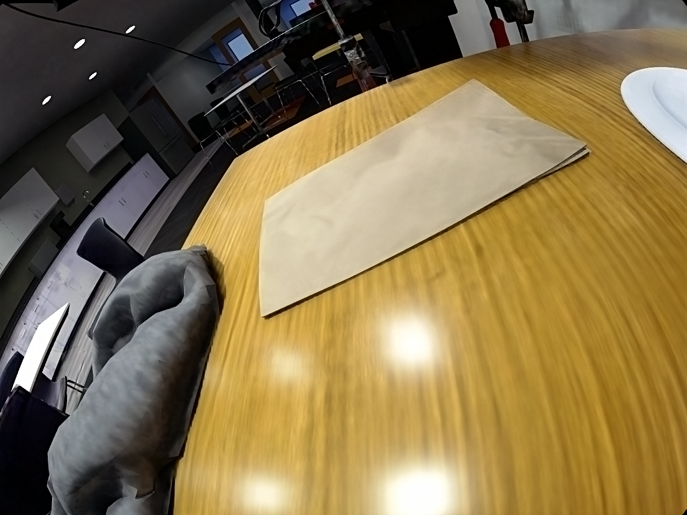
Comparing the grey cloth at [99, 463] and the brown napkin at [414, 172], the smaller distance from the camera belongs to the grey cloth.
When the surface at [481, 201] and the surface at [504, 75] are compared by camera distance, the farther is the surface at [504, 75].
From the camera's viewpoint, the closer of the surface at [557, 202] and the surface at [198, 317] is the surface at [557, 202].
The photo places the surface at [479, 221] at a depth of 9.9 cm.
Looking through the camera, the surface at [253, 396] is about 9.4 cm away.
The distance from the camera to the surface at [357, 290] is 10.5 cm.
